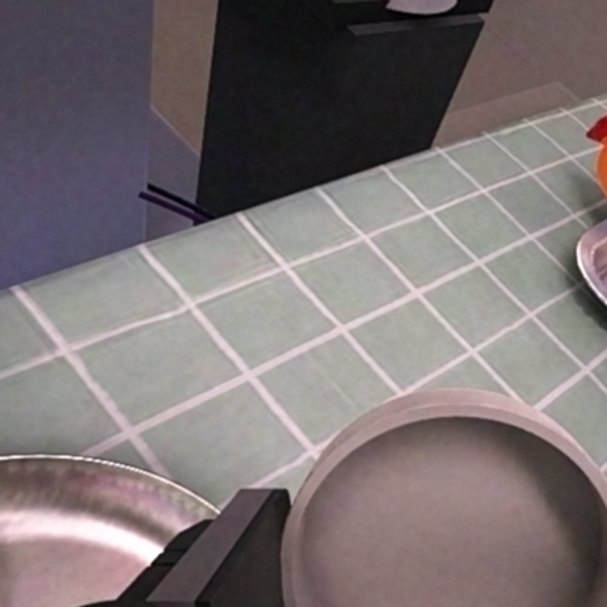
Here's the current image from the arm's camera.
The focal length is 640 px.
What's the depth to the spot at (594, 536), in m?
approx. 0.094m

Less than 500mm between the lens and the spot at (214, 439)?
yep

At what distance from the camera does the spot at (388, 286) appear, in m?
approx. 0.300m

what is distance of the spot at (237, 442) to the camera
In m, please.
approx. 0.230m

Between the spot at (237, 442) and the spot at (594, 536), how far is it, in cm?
approx. 15.3cm

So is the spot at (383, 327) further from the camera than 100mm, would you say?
yep

